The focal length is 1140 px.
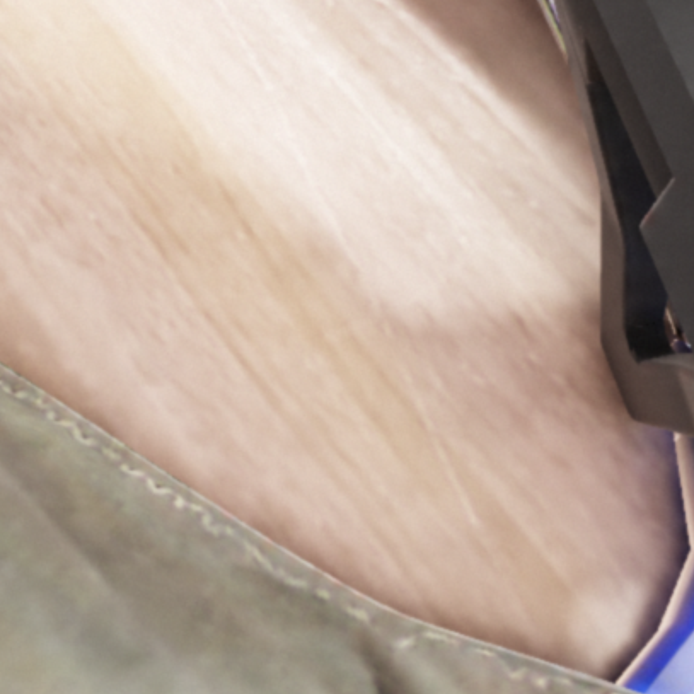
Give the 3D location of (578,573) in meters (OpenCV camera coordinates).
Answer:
(0.032, 0.031, 0.163)

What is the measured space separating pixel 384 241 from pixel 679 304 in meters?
0.105

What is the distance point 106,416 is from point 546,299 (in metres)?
0.071

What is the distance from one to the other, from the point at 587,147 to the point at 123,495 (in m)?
0.102

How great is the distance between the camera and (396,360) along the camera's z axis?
0.174 metres

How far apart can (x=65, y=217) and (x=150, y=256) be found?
0.050 feet

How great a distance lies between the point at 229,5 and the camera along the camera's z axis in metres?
0.202

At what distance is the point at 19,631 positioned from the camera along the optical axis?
0.129 meters

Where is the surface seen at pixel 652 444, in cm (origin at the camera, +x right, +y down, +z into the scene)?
(4.5, 1.4, 17.4)

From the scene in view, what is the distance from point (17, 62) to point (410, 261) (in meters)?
0.075

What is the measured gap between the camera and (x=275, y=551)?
0.489ft

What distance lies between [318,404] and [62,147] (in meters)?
0.061

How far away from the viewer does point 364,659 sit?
142 millimetres

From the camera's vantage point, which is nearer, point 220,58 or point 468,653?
point 468,653

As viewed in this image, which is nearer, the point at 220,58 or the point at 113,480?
the point at 113,480

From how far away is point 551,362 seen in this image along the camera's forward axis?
0.583ft

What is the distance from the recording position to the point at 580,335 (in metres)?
0.181

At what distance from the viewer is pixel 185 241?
17.8 cm

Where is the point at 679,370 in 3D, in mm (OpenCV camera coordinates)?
(40, 3, 143)

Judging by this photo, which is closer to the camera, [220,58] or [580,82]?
[580,82]

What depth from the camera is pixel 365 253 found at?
182 mm
